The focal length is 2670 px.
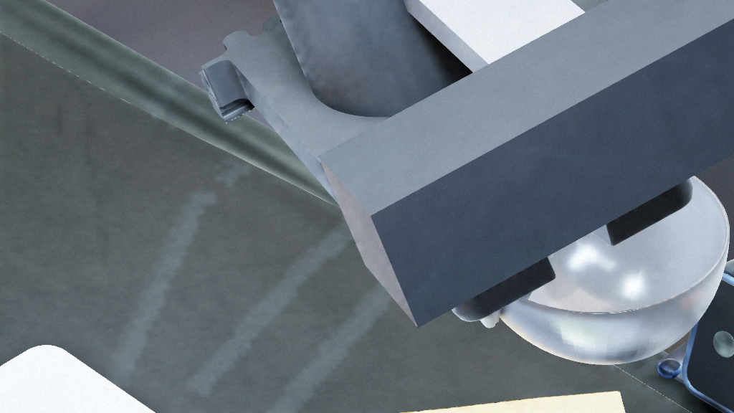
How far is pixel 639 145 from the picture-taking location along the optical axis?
462mm

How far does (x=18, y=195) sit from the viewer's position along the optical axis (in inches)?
36.43

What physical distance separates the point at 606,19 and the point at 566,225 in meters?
0.038

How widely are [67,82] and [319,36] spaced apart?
466 mm

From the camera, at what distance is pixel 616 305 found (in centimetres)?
66.2

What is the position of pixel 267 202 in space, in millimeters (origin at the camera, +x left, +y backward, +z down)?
(34, -919, -1)

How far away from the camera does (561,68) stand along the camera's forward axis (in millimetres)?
464

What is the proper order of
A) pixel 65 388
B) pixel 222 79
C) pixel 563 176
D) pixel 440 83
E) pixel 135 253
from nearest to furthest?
pixel 563 176
pixel 440 83
pixel 222 79
pixel 65 388
pixel 135 253

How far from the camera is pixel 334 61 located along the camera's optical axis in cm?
52.9

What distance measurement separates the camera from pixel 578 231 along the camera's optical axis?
0.465 meters

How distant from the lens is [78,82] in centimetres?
98.2

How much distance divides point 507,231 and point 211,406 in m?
0.385

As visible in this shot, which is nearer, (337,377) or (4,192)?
(337,377)

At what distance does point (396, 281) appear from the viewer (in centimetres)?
45.8

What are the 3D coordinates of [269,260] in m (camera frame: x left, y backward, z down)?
(0.032, -0.892, 0.018)

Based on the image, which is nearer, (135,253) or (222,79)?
(222,79)

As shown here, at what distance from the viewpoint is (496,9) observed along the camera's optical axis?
489mm

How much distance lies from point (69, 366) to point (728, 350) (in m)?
0.205

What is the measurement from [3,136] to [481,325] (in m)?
0.201

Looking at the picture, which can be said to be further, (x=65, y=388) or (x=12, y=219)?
(x=12, y=219)

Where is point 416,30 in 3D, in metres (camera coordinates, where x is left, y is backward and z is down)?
(-0.010, -0.519, -0.034)

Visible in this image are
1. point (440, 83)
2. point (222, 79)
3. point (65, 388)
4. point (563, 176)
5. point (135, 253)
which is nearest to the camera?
point (563, 176)

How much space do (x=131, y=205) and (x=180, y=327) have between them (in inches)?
2.77
